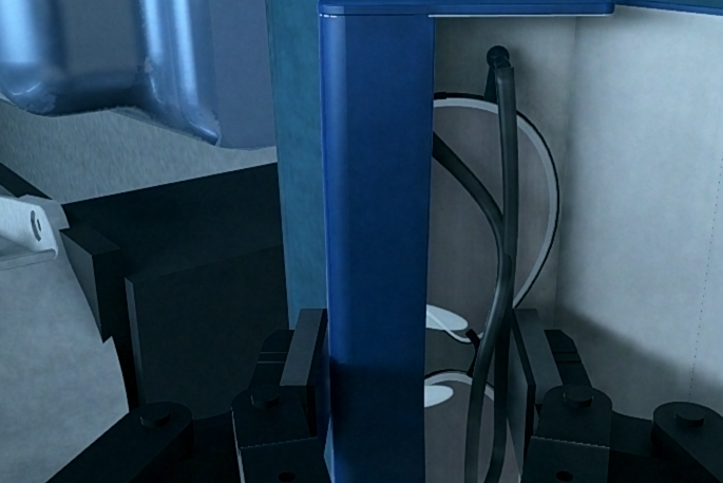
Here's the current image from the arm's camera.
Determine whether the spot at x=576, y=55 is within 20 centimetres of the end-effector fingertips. Yes.
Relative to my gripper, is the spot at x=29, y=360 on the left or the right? left
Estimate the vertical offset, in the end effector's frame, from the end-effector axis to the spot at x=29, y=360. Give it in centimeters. Shift 11.1 centimetres down to line up.
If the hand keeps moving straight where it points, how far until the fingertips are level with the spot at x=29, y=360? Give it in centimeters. 20.4 centimetres from the fingertips.
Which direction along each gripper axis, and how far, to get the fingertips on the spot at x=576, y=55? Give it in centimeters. Move 3.3 centimetres right, 6.5 centimetres up and 1.0 centimetres forward.
